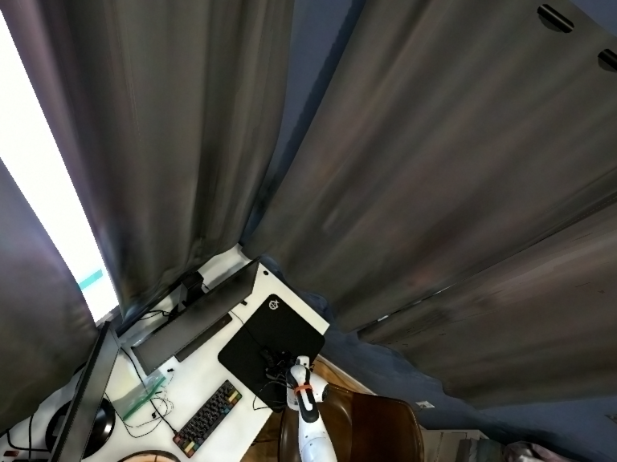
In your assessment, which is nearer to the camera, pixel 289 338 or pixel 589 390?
pixel 589 390

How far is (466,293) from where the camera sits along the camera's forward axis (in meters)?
1.146

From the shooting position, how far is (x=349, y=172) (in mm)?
1068

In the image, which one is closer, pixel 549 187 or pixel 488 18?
pixel 488 18

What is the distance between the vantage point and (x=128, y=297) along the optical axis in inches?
39.91

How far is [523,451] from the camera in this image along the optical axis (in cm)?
153.2

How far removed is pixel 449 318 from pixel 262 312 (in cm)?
91.7

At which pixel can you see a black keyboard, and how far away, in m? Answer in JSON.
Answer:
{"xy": [218, 411], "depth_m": 1.356}

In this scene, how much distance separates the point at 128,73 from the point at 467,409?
2.317 m

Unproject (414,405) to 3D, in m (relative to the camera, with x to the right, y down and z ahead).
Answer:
(0.756, 1.242, 2.209)

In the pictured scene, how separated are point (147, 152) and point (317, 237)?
2.696 feet

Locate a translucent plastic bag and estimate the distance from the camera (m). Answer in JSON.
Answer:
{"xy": [139, 395], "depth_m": 1.287}

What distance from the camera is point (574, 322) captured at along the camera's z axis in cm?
94.7

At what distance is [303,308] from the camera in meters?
1.769

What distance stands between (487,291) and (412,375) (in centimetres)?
107.8

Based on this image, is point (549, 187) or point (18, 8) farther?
point (549, 187)

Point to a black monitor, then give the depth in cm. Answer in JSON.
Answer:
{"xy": [188, 337], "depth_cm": 132.8}

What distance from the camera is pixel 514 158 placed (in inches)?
31.49

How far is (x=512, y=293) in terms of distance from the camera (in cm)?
105.4

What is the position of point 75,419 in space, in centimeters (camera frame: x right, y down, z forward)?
(-65.8, 53.4, 87.7)
